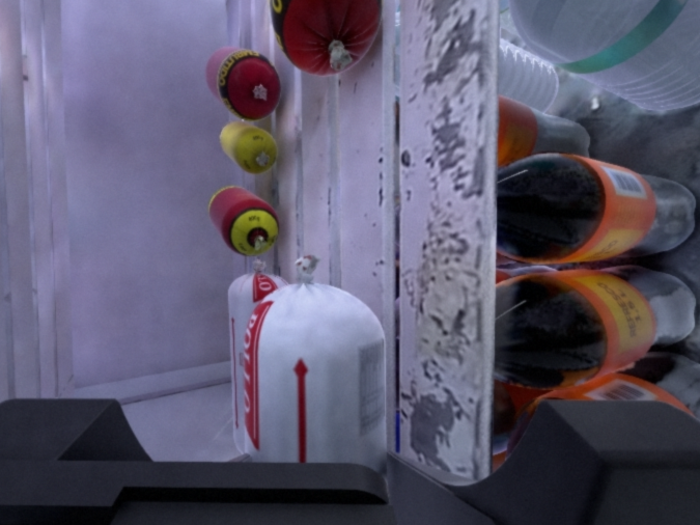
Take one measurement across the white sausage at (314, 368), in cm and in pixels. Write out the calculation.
True span ≈ 5.7 cm
Edges: (243, 368), (385, 368)
Span in the image = 385 - 243 = 142 px
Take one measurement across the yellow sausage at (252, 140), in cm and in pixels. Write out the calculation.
True span ≈ 4.6 cm
Edges: (233, 160), (264, 129)
Span in the image = √((264 - 233)² + (160 - 129)²) = 44 px
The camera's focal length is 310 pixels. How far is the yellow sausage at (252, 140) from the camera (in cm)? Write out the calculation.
Distance = focal length × true span / span in the image = 310 × 4.6 / 44 = 32.4 cm
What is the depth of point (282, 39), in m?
0.17
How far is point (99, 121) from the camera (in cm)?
47.6
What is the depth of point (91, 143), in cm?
47.3
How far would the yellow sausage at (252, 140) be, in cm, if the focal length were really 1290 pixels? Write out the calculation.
Distance = focal length × true span / span in the image = 1290 × 4.6 / 44 = 134.9 cm
